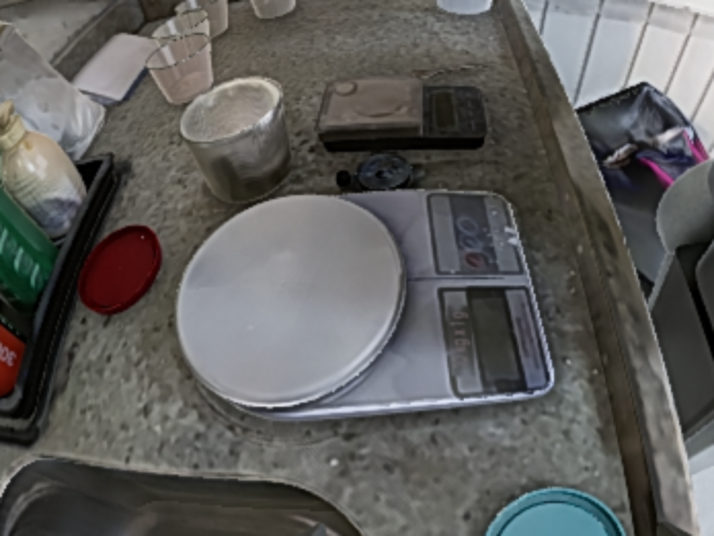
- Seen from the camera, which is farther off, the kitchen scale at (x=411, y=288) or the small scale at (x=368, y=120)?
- The small scale is further away.
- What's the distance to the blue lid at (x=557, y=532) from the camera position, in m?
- The depth is 0.190 m.
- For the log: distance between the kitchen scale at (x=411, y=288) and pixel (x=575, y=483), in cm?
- About 14.8 cm apart.
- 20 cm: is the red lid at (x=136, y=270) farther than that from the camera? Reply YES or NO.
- YES
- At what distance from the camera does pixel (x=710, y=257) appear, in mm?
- It's about 292 mm away.
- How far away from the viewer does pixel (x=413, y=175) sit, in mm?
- Around 355 mm.
